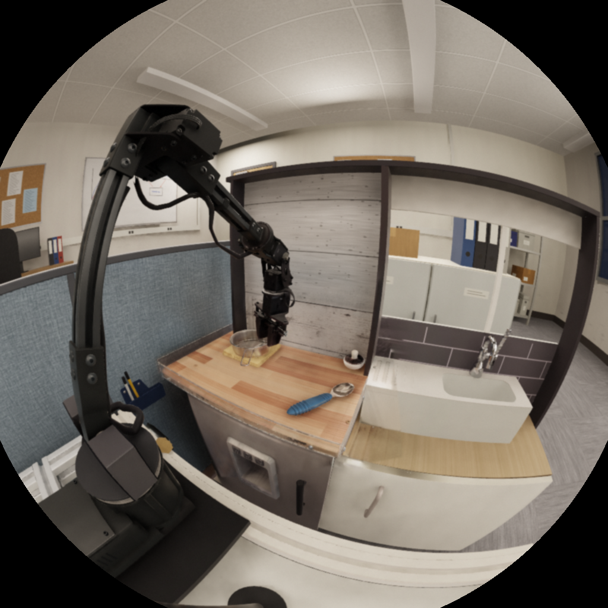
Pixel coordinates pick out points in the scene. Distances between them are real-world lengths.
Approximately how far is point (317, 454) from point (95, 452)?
0.312 m

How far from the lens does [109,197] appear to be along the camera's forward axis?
11.3 centimetres

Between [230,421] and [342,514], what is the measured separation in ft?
1.189

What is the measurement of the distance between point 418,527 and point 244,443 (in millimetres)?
457

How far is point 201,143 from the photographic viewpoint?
13.6 centimetres

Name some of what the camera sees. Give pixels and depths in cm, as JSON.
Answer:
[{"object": "spoon", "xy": [293, 410], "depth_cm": 33.1}, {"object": "silver metal vessel", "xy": [250, 341], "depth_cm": 56.5}, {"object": "cupboard", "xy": [451, 501], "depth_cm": 24.9}]

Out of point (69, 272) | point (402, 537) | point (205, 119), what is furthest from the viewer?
point (402, 537)

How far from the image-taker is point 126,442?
105 millimetres

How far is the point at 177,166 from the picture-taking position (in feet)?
0.525

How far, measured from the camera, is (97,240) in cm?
11.2

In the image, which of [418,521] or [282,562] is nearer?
[282,562]

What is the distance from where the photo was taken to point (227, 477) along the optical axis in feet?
1.691

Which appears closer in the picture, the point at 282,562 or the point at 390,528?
the point at 282,562

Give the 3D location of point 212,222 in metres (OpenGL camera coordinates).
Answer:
(-0.103, 0.091, -0.232)

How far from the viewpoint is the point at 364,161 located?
33.5cm

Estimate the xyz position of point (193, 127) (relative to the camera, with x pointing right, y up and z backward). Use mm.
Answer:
(-83, 133, -122)

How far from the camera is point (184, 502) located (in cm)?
15.6

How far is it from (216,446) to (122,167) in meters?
0.577
